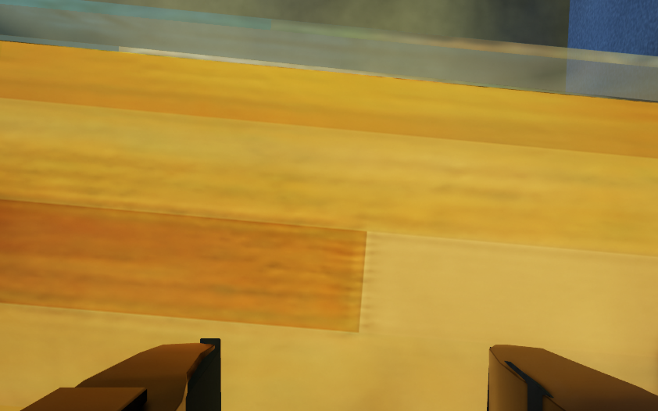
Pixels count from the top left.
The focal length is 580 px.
What's the range from the camera to point (416, 168)? Give it in m. A rough figure will do.

0.18

If I'm looking through this camera, how far away is point (89, 342)? Give it in m. A rough figure will do.

0.17

Does point (445, 176) sit beyond the 0.3 meters mark from the camera? True or false?

false

Can you estimate how far point (66, 195) is from point (89, 342)? Give it in m. A rough figure will do.

0.04

Is point (317, 103) out past 0.12 meters from the camera? True or false?

true

Quick one: depth of point (309, 243)? Give it in m. A rough figure will do.

0.17

What's the range from the camera to point (23, 71)? Give it in m. A rough figure will do.

0.18

i need the depth for point (66, 195)
Give it in m. A rough figure will do.

0.18

